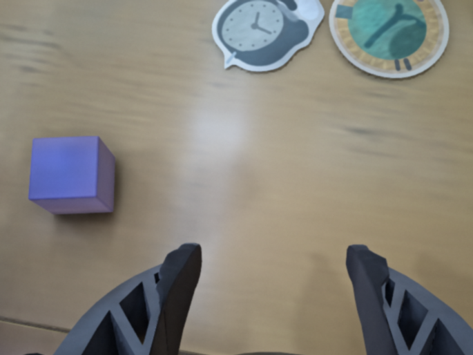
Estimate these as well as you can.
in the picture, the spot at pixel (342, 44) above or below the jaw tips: Above.
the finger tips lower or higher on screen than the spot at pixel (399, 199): Lower.
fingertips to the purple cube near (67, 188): 11 centimetres.
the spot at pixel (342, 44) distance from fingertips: 16 centimetres.
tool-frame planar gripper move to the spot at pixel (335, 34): Right 4 centimetres, up 3 centimetres.
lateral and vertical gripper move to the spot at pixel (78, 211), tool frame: Left 9 centimetres, down 3 centimetres.
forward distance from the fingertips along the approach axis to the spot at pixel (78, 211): 8 centimetres.
